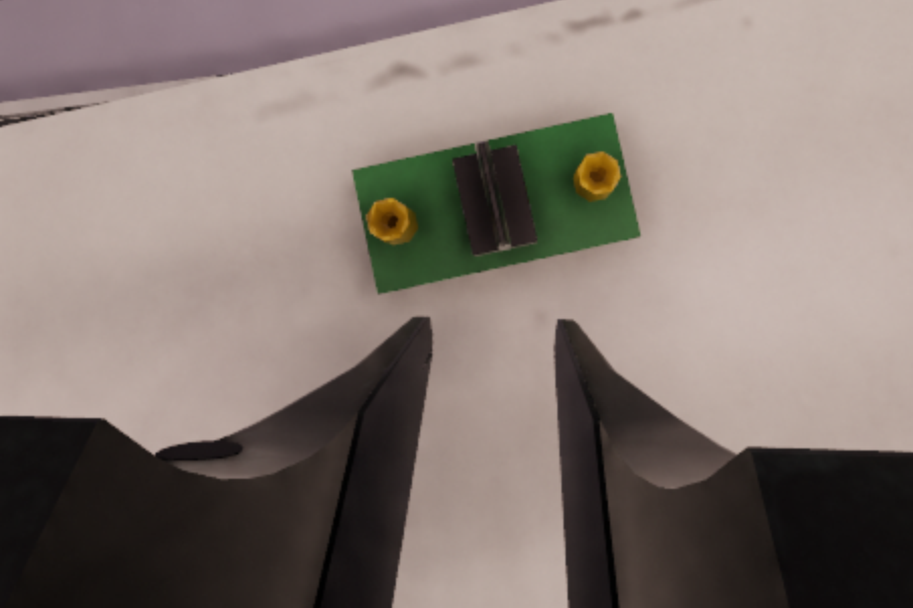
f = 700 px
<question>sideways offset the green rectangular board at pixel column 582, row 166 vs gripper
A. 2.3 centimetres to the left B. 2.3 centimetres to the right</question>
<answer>B. 2.3 centimetres to the right</answer>
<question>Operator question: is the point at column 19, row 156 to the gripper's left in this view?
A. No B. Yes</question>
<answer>B. Yes</answer>
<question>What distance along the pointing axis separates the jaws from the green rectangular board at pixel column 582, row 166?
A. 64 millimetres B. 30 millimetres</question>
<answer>A. 64 millimetres</answer>
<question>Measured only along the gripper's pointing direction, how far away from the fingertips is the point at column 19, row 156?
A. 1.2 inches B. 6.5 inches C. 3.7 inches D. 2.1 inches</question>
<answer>C. 3.7 inches</answer>
